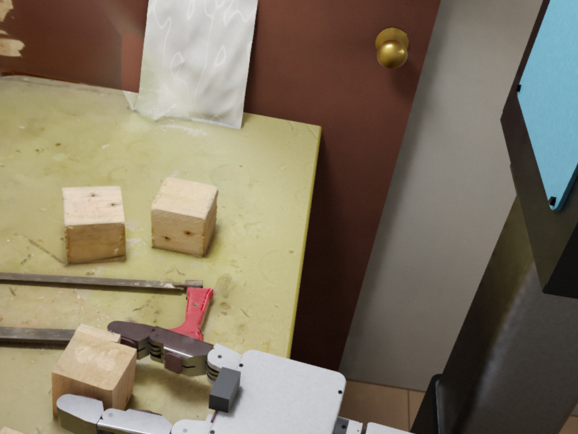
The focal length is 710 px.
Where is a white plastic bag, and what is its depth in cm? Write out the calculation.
Pixel: (203, 32)
Edge pixels: (143, 50), (249, 63)
Size in pixels = √((249 - 143)² + (63 - 50)²) = 107 px
Physical size ≈ 18.9 cm
Depth = focal length × physical size / size in pixels = 710 × 18.9 / 107 = 125.4 cm
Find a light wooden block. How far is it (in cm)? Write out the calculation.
Pixel: (194, 208)
Edge pixels: (176, 252), (190, 180)
Size in pixels = √((190 - 176)² + (252 - 180)²) = 73 px
Physical size ≈ 10.9 cm
Depth = focal length × physical size / size in pixels = 710 × 10.9 / 73 = 106.0 cm
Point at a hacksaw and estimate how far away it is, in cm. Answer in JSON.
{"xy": [195, 320], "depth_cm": 93.5}
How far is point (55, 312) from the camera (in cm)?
93.6
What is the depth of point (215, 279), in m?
1.031
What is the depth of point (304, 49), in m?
1.302
